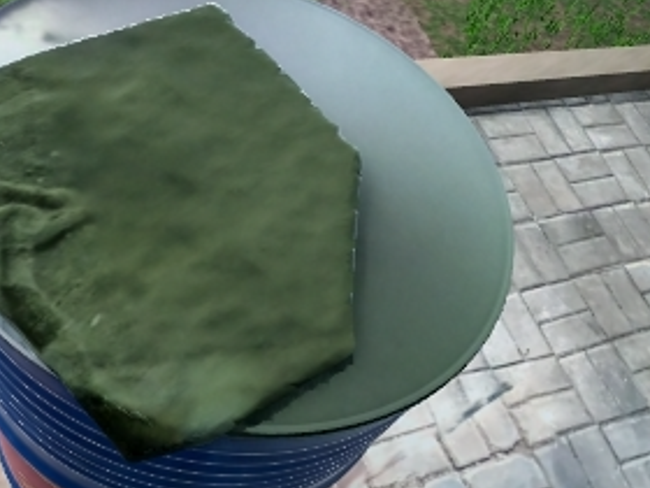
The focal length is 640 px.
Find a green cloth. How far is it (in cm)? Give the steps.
Pixel: (226, 273)
Opposite edges: (1, 65), (314, 378)
Apparent span = sqrt((314 - 1)^2 + (378 - 65)^2) = 443 px
Real span ≈ 38.6 cm
Distance from the camera = focal length * real span / apparent span = 640 * 38.6 / 443 = 55.8 cm
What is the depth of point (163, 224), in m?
0.512
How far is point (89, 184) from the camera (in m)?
0.514
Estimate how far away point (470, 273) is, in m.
0.614
